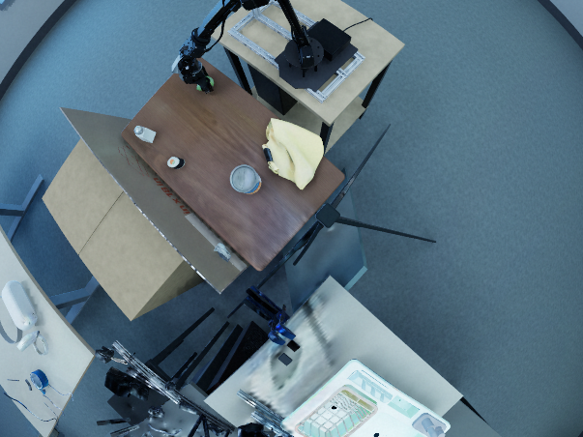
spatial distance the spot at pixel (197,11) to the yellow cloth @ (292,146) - 1.50 m
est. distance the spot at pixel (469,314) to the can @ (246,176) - 1.47 m
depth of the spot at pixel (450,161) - 1.42 m
